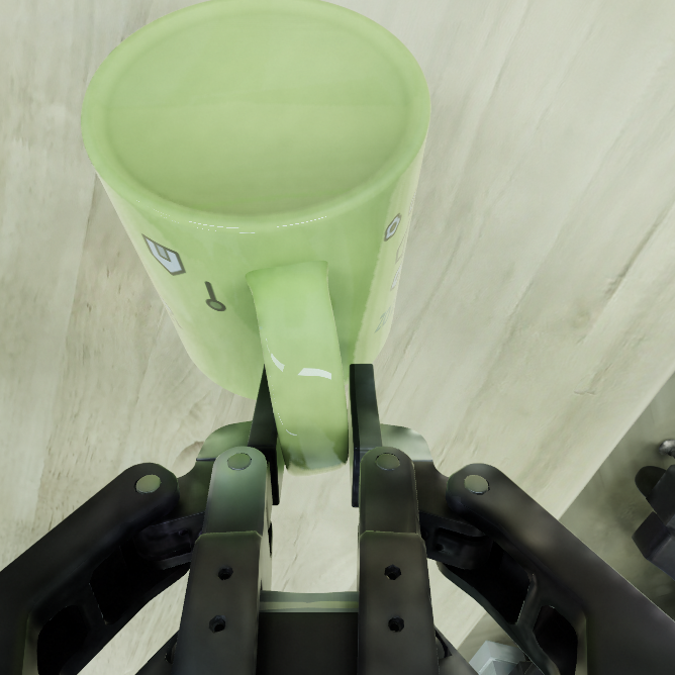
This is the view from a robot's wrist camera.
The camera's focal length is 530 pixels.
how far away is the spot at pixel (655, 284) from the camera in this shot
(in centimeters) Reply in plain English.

Somewhere near 32.3 centimeters.

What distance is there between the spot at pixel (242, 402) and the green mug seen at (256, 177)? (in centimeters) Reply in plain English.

Just about 25.6 centimeters.

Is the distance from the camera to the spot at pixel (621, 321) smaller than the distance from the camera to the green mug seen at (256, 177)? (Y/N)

N.

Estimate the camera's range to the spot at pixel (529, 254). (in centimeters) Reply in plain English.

Depth: 31.4 centimeters.

